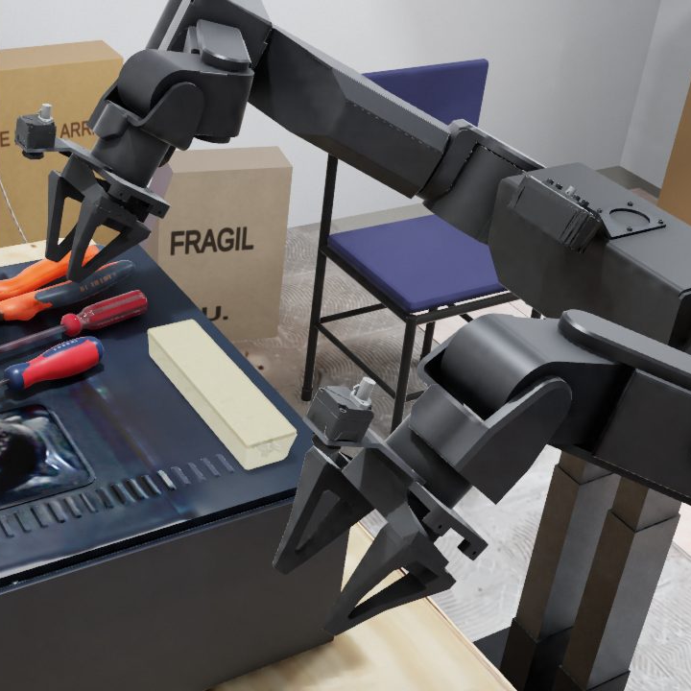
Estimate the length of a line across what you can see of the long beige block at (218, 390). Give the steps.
Actual span ≈ 5.1 cm
Edge pixels: (196, 410), (242, 371)
Span in pixels = √((242 - 196)² + (410 - 371)²) = 60 px
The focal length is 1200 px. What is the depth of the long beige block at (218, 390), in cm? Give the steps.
Depth = focal length · actual span / span in pixels = 1200 · 5.1 / 60 = 102.0 cm
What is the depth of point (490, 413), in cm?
68.9
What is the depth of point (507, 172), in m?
1.293
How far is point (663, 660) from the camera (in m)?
2.388
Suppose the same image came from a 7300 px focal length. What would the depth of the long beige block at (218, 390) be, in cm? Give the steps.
Depth = focal length · actual span / span in pixels = 7300 · 5.1 / 60 = 620.5 cm
